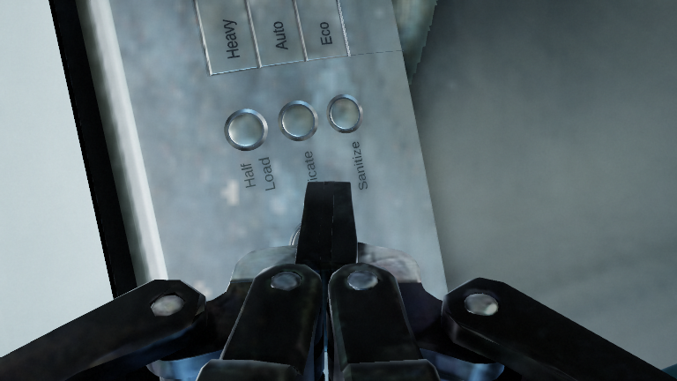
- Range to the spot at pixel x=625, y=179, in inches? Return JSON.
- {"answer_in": 9.1}
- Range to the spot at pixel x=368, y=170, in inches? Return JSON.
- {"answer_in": 6.5}
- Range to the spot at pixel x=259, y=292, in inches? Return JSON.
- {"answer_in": 3.2}
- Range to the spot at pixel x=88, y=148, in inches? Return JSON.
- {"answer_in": 8.1}
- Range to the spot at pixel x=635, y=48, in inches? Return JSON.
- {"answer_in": 9.6}
